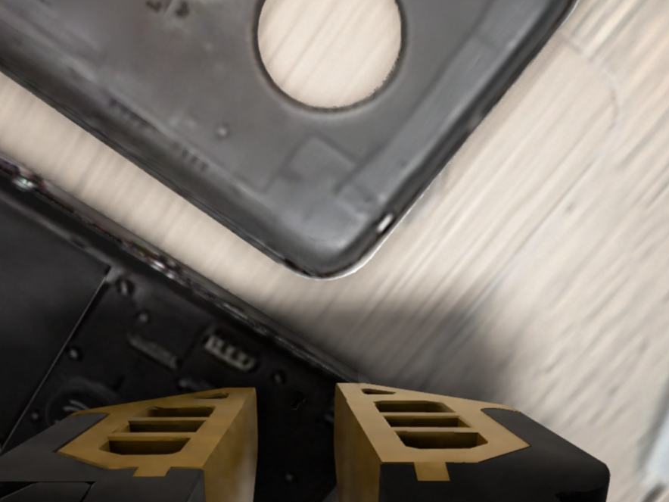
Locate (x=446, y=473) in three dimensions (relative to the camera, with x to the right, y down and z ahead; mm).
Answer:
(12, 25, 93)

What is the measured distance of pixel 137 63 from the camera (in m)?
0.14

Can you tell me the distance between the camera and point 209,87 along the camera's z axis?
0.478 ft

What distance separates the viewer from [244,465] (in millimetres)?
136

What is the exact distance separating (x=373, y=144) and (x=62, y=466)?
0.08 meters

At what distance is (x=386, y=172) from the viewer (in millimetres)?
152

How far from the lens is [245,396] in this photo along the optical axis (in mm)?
141

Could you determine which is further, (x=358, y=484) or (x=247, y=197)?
(x=247, y=197)

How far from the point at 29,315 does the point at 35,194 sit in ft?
0.09

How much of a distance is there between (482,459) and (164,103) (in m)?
0.08

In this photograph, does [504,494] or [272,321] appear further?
[272,321]

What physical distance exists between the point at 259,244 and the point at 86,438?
0.05 meters

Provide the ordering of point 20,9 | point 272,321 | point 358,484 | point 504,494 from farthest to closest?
1. point 272,321
2. point 20,9
3. point 358,484
4. point 504,494

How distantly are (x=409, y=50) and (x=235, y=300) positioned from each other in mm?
56

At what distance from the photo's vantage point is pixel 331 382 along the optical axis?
6.35 inches

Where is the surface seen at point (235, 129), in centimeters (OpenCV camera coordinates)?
(-1.7, -2.1, 14.8)

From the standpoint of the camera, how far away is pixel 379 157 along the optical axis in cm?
15.1

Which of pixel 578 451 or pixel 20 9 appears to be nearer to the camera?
pixel 578 451

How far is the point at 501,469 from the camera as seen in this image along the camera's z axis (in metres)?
0.09

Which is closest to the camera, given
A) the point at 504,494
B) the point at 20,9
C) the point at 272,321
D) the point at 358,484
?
the point at 504,494

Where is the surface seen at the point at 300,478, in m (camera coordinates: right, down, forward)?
(-0.007, 0.046, 0.169)

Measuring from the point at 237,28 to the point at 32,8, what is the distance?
34mm

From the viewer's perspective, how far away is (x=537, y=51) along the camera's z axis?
14.0cm
